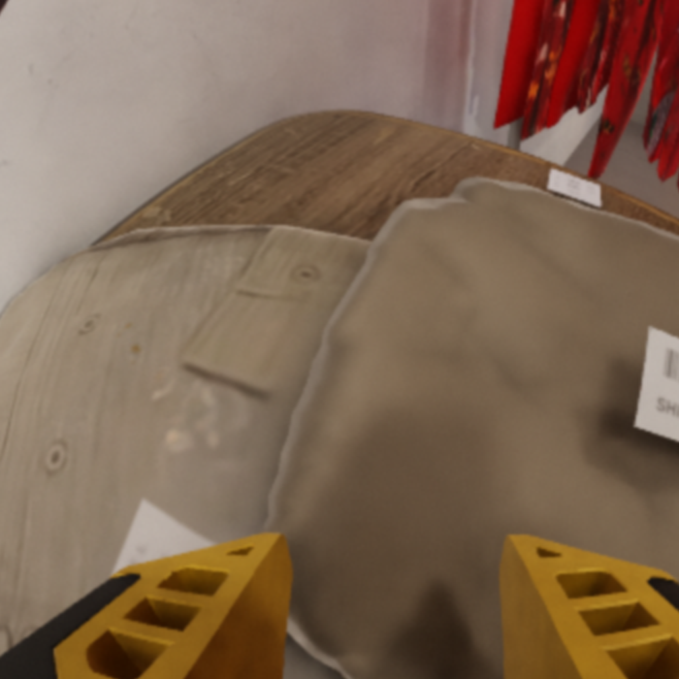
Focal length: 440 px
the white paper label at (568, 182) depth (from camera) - 270 mm
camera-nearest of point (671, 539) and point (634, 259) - point (671, 539)
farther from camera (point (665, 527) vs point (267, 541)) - point (665, 527)
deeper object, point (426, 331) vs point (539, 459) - point (426, 331)
